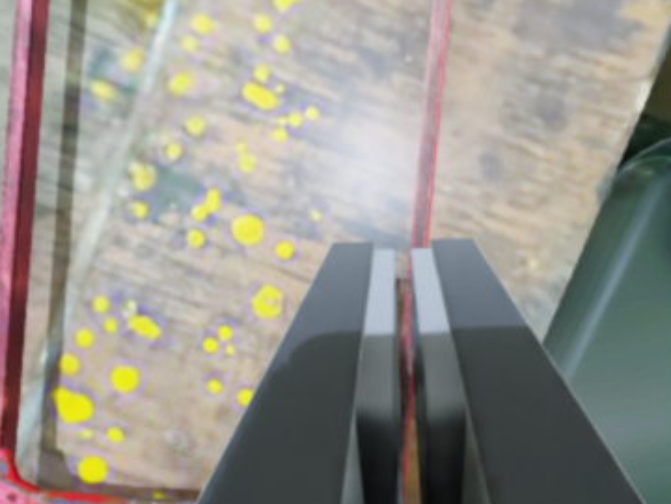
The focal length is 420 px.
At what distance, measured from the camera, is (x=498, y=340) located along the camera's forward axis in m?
0.04

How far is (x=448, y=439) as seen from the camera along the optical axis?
30mm

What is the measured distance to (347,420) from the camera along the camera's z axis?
0.03 meters

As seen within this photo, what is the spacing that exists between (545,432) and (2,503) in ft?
0.32

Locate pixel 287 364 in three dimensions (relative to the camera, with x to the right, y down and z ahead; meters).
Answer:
(-0.004, 0.010, 0.035)

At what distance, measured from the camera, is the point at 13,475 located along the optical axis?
0.08m

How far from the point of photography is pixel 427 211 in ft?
0.24

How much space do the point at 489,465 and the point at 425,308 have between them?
2.2cm

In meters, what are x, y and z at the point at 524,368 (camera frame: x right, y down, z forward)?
(0.015, 0.009, 0.031)

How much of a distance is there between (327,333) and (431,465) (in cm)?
1.5

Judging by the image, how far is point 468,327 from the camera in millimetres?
38

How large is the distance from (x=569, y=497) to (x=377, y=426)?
0.01 metres

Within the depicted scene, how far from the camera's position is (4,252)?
0.274ft

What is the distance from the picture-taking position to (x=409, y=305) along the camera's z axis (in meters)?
0.07

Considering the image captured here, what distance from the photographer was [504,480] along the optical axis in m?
0.02

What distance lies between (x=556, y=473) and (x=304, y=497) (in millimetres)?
15

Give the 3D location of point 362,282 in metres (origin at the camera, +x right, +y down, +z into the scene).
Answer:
(0.003, 0.004, 0.050)
